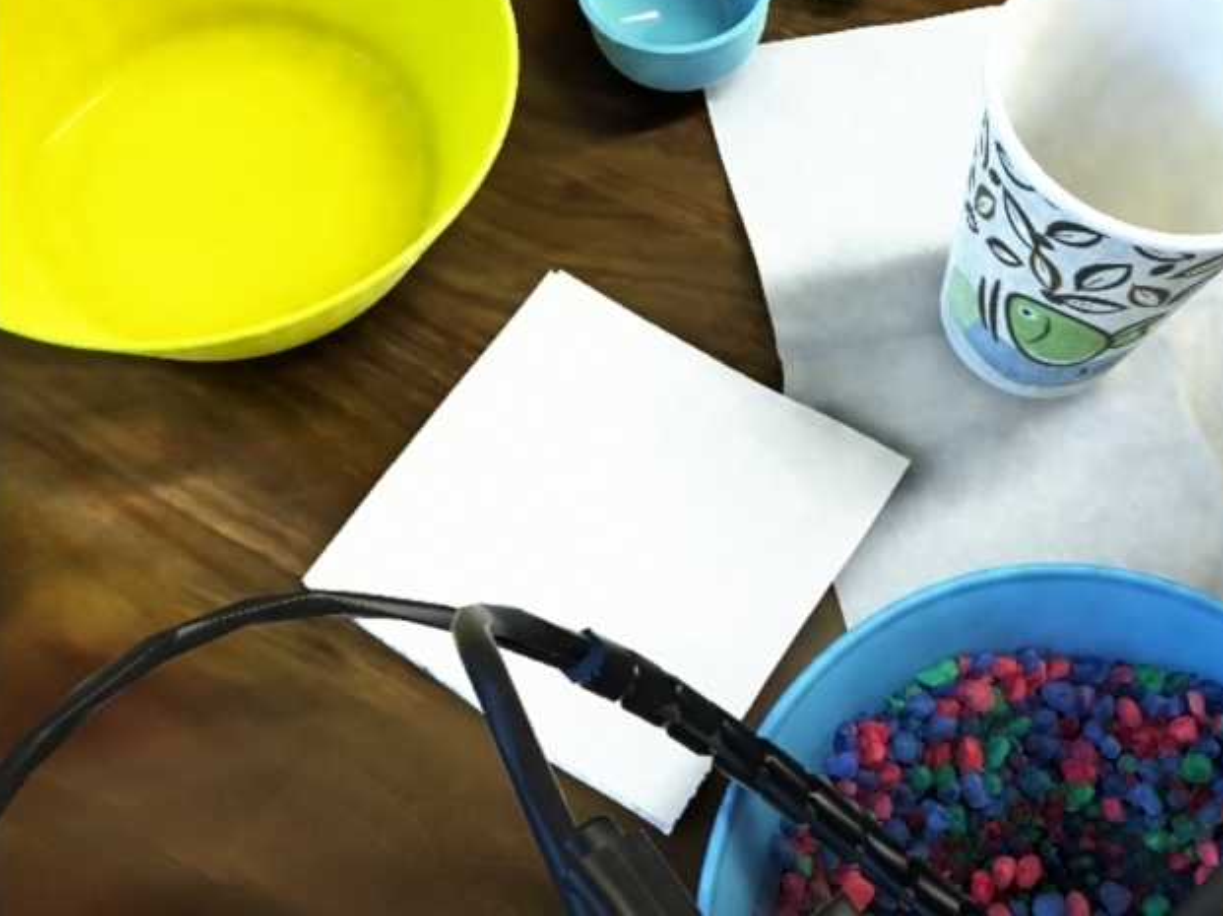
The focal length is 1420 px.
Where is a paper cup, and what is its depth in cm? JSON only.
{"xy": [1076, 237], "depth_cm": 33.7}
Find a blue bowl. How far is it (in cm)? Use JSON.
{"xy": [1200, 631], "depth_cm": 34.3}
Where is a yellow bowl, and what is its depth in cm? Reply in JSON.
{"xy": [203, 144], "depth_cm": 44.1}
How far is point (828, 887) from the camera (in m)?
0.332
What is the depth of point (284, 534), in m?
0.393
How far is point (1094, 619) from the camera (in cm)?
34.7
